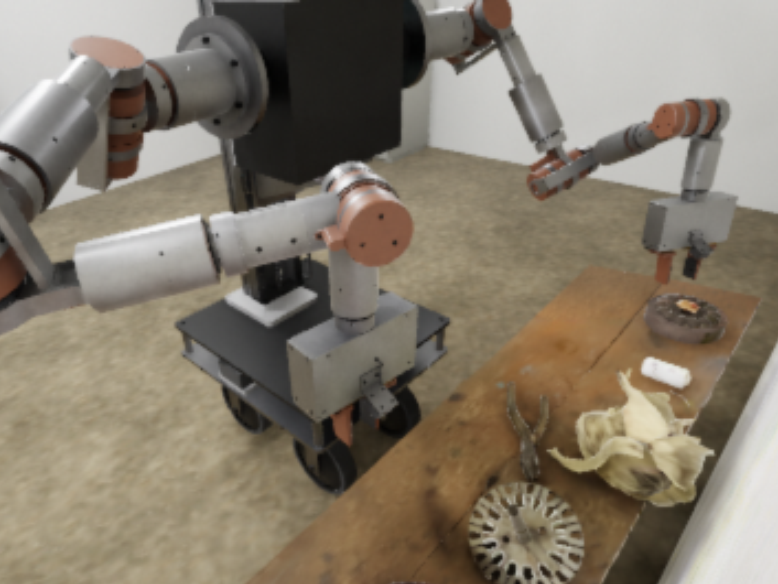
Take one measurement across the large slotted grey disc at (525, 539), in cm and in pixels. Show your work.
Actual size ≈ 14.0 cm
Edge pixels: (488, 577), (565, 500)
Size in pixels = √((565 − 488)² + (577 − 500)²) = 109 px
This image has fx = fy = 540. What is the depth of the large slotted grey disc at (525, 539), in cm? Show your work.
Depth = focal length × actual size / size in pixels = 540 × 14.0 / 109 = 69.4 cm
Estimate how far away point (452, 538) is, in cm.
73.7
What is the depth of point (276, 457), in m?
1.489
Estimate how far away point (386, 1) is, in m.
0.934
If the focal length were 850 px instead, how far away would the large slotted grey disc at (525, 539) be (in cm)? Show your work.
Depth = focal length × actual size / size in pixels = 850 × 14.0 / 109 = 109.2 cm
